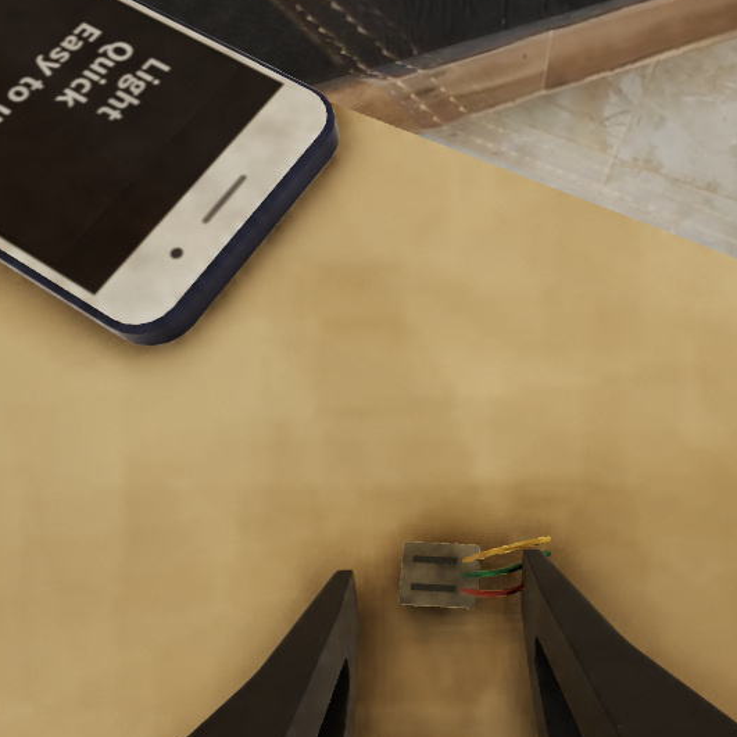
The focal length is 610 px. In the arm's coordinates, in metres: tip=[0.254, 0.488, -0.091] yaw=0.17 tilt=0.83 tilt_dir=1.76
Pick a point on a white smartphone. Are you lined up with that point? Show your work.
White smartphone: pixel (92, 175)
Going straight down, the gripper lands at: (439, 584)
Gap right in the image ≈ -0.076 m
Gap up in the image ≈ 0.092 m
Image right, in the arm's axes = (cos(yaw), sin(yaw)) = (cos(0.17), sin(0.17)) = (0.986, 0.169)
Image up, in the arm's axes = (-sin(yaw), cos(yaw)) = (-0.169, 0.986)
Move = gap right · image right + gap up · image up = -0.076 · (0.986, 0.169) + 0.092 · (-0.169, 0.986) = (-0.090, 0.078) m
New position = tip + move = (0.254, 0.488) + (-0.090, 0.078) = (0.164, 0.566) m
Distance to move = √((-0.090)² + 0.078²) = 0.119 m
Lined up (within 0.02 m)? 0.119 ≥ 0.02, so no
